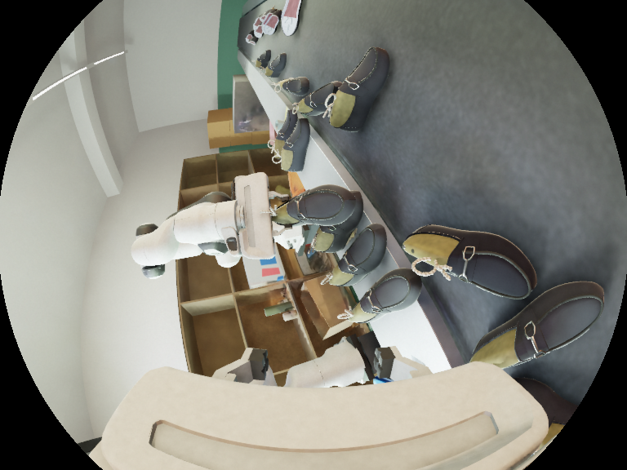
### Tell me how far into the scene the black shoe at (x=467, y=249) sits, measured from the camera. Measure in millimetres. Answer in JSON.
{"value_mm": 247}

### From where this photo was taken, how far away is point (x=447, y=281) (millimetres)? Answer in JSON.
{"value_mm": 349}

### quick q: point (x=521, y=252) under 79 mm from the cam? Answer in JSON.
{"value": false}

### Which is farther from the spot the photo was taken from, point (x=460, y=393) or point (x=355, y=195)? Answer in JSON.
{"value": "point (x=355, y=195)"}

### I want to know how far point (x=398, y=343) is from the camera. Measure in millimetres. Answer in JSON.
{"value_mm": 453}

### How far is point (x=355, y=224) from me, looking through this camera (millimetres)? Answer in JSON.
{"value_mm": 529}

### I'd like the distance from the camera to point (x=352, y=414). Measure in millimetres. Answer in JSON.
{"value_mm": 69}

